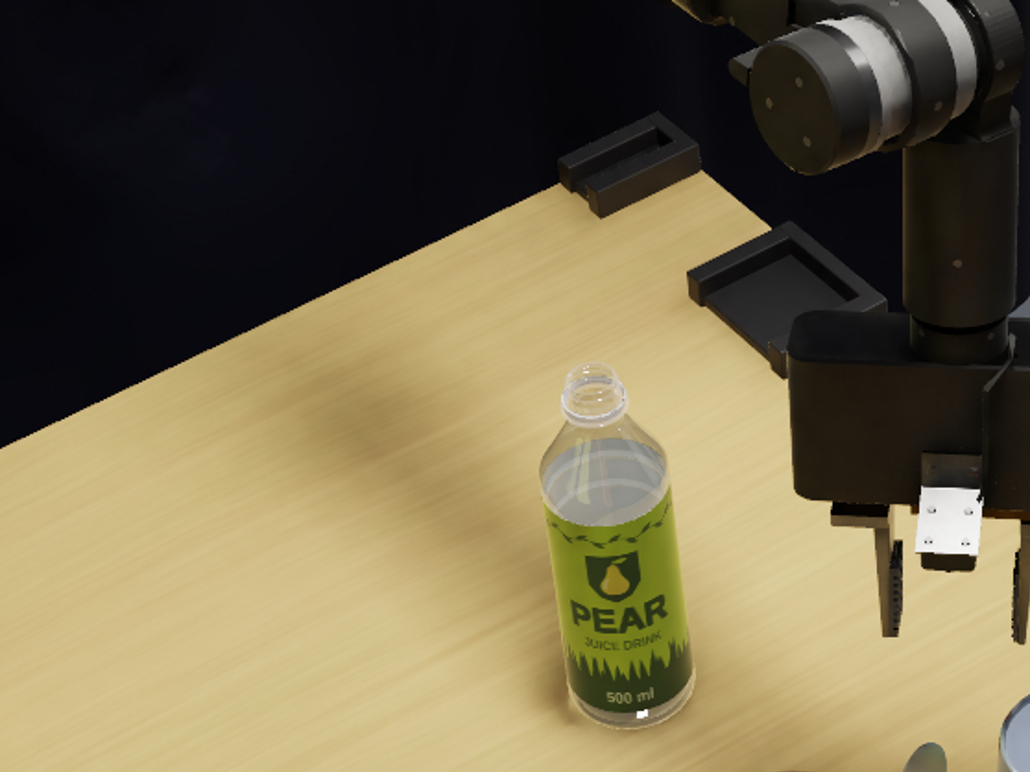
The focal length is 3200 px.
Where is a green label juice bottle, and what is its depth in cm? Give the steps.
Pixel: (637, 597)
Endpoints: (550, 553), (677, 537)
Size in the image = sqrt((677 - 550)**2 + (553 - 537)**2) = 128 px
Actual size ~ 6.4 cm
Depth = focal length * actual size / size in the image = 3200 * 6.4 / 128 = 160.0 cm
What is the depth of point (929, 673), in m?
1.685
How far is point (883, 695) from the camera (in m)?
1.678
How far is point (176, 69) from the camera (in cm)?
244.1
